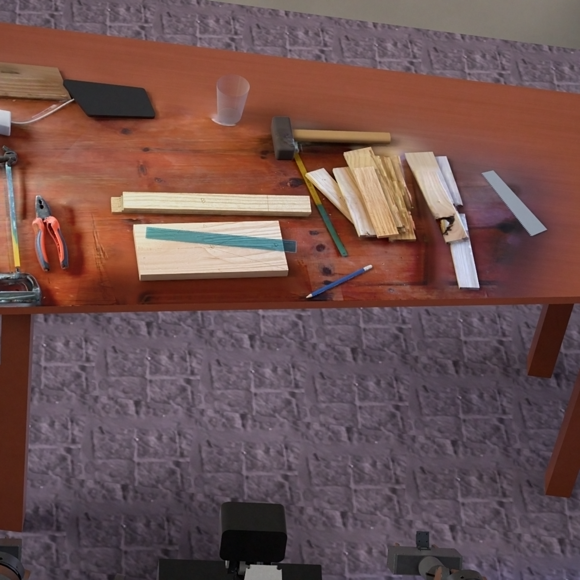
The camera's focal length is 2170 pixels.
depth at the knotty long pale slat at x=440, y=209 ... 15.2 feet
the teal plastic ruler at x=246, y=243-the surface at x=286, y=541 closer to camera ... the surface at x=286, y=541
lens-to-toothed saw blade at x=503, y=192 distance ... 15.5 feet
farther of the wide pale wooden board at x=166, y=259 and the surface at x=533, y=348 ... the surface at x=533, y=348
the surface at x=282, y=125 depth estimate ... 15.5 feet
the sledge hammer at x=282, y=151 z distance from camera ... 15.4 feet
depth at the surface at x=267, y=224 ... 14.9 feet
